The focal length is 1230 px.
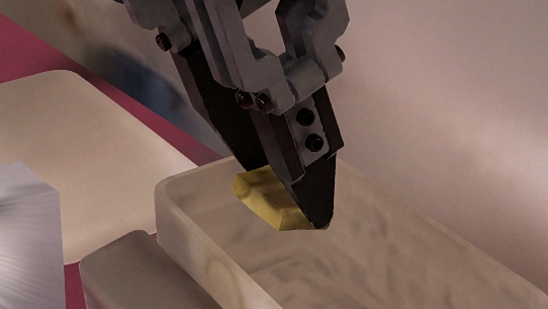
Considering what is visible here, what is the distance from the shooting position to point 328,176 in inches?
15.10

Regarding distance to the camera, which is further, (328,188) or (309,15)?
(328,188)

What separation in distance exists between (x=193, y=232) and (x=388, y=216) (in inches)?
2.76

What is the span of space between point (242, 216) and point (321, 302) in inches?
1.73

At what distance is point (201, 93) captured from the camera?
393mm

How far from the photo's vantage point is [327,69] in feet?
1.115

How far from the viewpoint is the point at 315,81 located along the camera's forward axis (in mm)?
339

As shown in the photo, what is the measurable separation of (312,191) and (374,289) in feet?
0.271

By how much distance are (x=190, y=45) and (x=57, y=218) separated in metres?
0.072

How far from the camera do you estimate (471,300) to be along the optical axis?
1.329 feet

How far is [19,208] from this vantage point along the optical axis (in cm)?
37.9

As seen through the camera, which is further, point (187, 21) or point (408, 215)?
point (408, 215)

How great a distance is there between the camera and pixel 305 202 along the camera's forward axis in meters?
0.384

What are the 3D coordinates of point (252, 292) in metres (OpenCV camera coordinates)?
(-0.007, 0.043, 0.380)

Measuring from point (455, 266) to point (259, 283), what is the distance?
0.096 m

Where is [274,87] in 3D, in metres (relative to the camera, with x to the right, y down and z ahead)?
(0.000, -0.018, 0.334)

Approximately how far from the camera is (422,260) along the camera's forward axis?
0.422 m

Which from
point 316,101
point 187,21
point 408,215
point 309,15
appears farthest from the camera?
point 408,215

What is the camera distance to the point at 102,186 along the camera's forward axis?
511 millimetres

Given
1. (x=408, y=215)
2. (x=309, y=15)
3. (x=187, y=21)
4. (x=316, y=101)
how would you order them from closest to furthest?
(x=309, y=15) → (x=316, y=101) → (x=187, y=21) → (x=408, y=215)

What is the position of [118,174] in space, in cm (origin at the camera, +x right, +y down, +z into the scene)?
(-6.5, 0.9, 51.9)

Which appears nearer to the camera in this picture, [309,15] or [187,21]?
[309,15]
